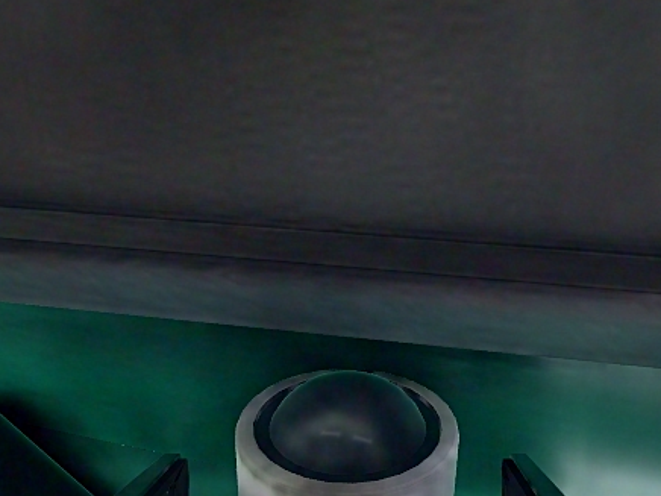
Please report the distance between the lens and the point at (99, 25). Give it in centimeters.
14.0 cm
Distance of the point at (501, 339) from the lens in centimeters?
11.1 cm
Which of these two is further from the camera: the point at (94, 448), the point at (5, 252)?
the point at (94, 448)
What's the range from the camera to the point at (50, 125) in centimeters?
15.0 cm
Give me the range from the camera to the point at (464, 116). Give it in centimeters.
12.6 cm
